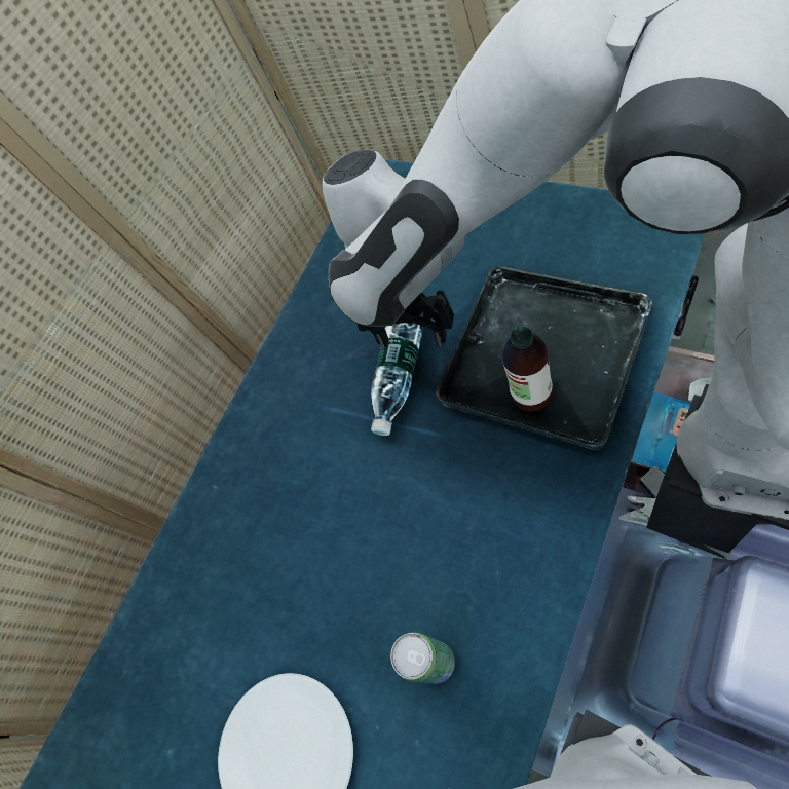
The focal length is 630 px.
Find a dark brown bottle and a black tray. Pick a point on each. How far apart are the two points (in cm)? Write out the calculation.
Dark brown bottle: pixel (528, 397), depth ≈ 97.1 cm
Black tray: pixel (606, 345), depth ≈ 103.3 cm
Gap in the image plane ≈ 16.5 cm
Depth gap = 103.3 − 97.1 = 6.2 cm
Straight-line distance = √(gap in the image plane² + depth gap²) = √(16.5² + 6.2²) = 17.6 cm
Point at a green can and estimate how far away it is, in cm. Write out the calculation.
Pixel: (439, 666)
Edges: (418, 681), (426, 636)
Size in the image = √((426 − 418)² + (681 − 636)²) = 46 px
Actual size ≈ 5.3 cm
Depth = focal length × actual size / size in the image = 630 × 5.3 / 46 = 72.6 cm
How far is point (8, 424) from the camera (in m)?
1.162
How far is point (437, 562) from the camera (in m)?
0.960
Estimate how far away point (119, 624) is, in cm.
106.2
